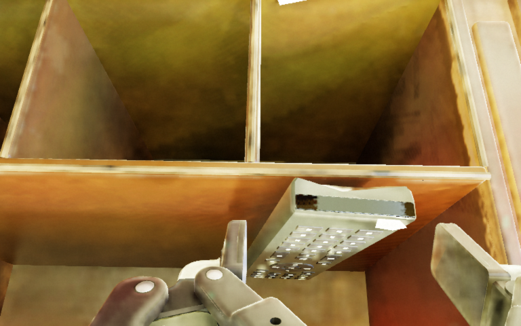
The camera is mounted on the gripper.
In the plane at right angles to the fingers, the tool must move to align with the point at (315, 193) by 0.9 cm left and 1.5 cm up.
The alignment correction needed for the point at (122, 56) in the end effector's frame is 13.1 cm left and 6.3 cm up.
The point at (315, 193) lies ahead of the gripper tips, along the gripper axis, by 0.5 cm.
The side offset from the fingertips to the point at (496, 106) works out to 8.8 cm right.
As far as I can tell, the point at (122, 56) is 30.2 cm from the camera.
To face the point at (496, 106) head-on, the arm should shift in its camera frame up.
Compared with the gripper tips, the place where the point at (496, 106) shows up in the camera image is higher.
